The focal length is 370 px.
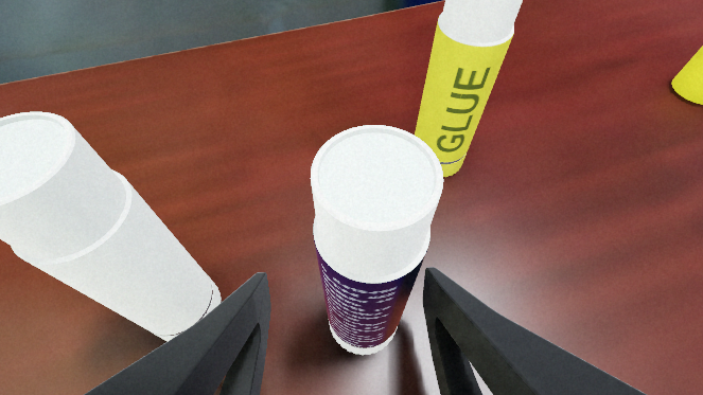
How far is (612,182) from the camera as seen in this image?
6.68 inches

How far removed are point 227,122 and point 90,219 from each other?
0.128m

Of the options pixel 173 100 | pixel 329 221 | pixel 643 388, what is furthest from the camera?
pixel 173 100

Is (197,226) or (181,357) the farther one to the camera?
(197,226)

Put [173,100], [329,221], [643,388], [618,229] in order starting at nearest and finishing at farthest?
[329,221] < [643,388] < [618,229] < [173,100]

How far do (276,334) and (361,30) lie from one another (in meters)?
0.193

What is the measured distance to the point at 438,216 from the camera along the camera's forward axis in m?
0.160

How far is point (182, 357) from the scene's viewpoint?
6.4 cm

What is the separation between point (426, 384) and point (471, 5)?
0.120 m

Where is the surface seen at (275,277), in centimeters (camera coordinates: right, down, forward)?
(-3.0, 3.1, 14.4)

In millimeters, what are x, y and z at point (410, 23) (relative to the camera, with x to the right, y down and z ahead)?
(39, -116, 241)

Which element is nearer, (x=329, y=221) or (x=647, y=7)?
(x=329, y=221)

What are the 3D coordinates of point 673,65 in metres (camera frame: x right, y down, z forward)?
(0.191, -0.079, 0.217)

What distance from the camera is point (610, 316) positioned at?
137 mm

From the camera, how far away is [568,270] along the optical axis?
0.480 ft

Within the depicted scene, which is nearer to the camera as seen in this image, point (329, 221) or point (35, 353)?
point (329, 221)

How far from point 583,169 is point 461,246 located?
0.075 m

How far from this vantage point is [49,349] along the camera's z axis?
130 millimetres

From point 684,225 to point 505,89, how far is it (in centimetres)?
10.3

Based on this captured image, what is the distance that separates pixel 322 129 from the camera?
7.40 inches

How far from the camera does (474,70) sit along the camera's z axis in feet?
0.395

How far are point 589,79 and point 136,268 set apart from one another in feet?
0.785

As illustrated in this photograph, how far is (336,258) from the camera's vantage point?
0.231 ft
